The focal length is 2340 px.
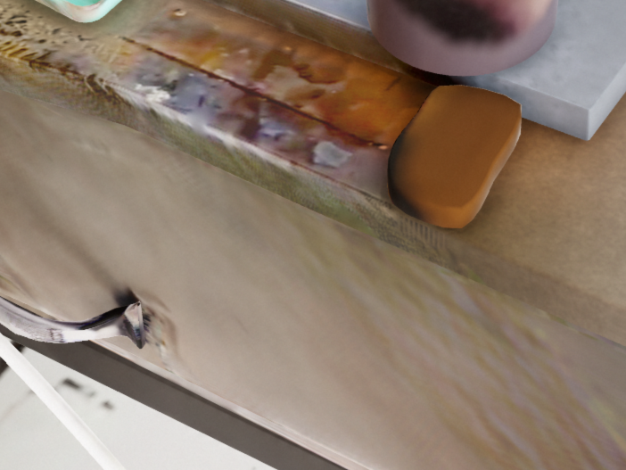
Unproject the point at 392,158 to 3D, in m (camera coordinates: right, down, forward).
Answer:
(0.030, -0.029, 0.882)

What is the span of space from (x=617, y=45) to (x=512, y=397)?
5.71 inches

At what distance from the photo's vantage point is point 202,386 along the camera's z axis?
1.058m

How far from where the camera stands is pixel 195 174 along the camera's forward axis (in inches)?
37.29

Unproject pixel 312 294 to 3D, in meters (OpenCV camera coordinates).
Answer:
(0.000, 0.025, 0.960)

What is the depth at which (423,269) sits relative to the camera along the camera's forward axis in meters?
0.906

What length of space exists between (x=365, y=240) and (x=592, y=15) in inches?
5.00

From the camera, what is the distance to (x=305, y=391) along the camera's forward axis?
101.3cm

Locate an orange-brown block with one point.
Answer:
[447, 167]

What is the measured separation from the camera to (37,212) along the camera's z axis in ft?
3.395

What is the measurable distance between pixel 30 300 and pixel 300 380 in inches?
6.07

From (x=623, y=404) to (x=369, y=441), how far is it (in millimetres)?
153

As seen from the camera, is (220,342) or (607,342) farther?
(220,342)

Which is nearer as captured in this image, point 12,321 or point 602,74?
point 602,74

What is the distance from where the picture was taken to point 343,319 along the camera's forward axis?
3.148 feet

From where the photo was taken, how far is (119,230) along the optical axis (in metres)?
1.007

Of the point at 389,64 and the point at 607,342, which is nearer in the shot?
the point at 607,342

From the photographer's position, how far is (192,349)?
1.041 m
